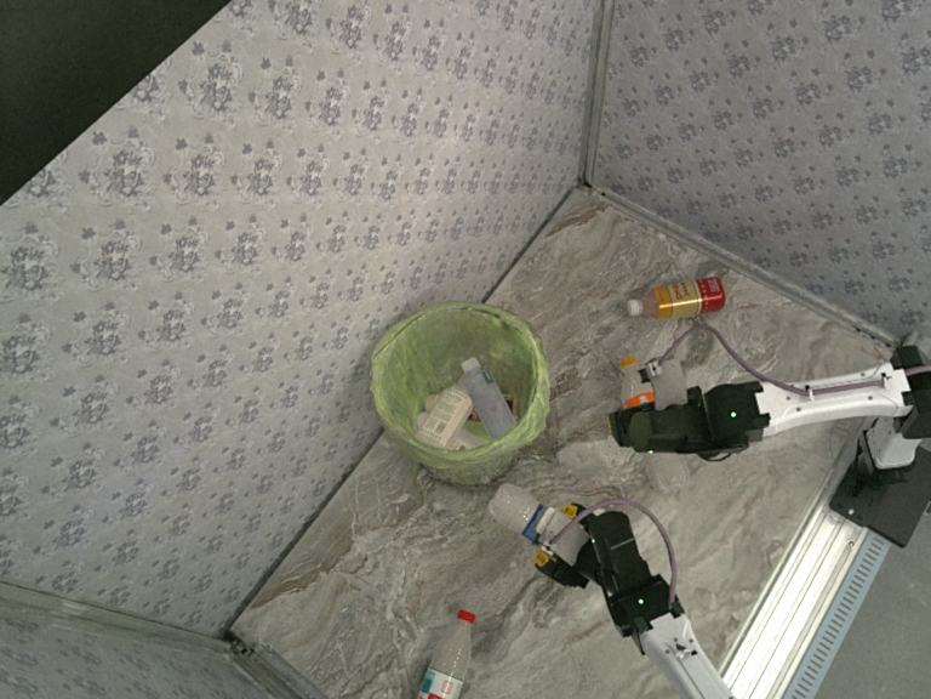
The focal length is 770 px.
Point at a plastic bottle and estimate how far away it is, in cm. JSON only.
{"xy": [684, 294], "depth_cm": 148.3}
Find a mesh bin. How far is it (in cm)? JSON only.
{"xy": [495, 481], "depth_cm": 141.3}
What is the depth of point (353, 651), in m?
1.307
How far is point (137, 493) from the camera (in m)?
0.933
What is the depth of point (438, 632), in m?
1.310
